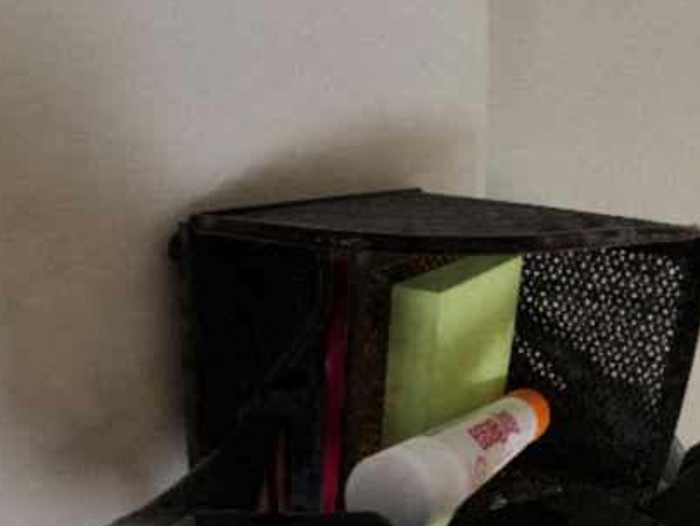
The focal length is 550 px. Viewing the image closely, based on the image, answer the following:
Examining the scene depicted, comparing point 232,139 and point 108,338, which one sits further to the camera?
point 232,139

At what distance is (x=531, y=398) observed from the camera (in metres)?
0.164

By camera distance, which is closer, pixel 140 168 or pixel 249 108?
pixel 140 168

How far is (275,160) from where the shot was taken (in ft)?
0.518

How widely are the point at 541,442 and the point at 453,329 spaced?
0.298 feet

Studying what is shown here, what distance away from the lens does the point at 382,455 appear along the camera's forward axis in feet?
0.266

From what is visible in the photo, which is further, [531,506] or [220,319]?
[220,319]

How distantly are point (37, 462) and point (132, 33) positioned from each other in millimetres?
95

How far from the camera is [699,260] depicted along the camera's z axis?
0.149 metres

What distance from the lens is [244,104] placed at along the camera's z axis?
143mm

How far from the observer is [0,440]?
8.9cm

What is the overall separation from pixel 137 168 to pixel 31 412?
5.8 cm

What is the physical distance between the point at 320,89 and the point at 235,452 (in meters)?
0.121

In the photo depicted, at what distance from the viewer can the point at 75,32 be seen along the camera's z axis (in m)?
0.094

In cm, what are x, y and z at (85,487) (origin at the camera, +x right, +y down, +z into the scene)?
(-6.0, 5.2, 10.9)

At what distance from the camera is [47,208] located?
3.76 inches

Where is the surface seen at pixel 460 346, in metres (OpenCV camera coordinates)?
(0.027, 0.020, 0.130)

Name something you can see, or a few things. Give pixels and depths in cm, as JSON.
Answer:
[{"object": "orange capped white marker", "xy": [445, 466], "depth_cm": 8.5}, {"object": "black mesh organizer", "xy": [249, 336], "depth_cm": 11.8}]
